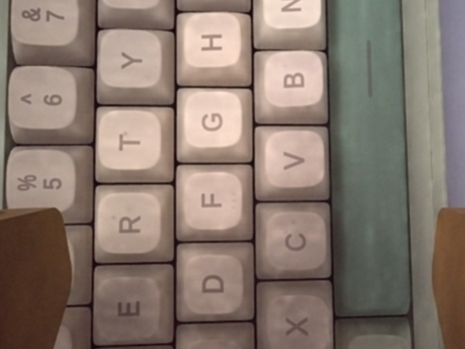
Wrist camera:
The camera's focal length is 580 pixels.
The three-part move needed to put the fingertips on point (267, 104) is 0 cm to the right, 1 cm up and 5 cm forward.
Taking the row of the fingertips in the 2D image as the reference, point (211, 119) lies above it.
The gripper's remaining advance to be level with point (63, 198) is 3 cm.
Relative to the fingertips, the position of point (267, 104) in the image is higher.
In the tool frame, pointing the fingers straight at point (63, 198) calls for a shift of 4 cm to the left and 1 cm down.
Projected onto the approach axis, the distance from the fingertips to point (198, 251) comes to 3 cm.
